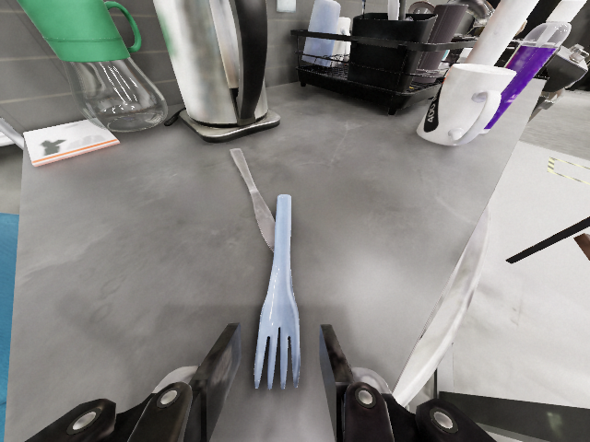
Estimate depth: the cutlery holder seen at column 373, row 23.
Roughly 34.2 centimetres.
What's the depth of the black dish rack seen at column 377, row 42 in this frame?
Roughly 35.3 centimetres.
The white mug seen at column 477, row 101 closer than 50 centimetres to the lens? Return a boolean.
True
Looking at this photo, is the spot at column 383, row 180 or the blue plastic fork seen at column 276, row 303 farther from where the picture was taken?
The spot at column 383, row 180.
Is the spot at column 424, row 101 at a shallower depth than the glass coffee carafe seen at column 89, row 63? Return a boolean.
False
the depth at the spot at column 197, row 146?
Roughly 29.8 centimetres.
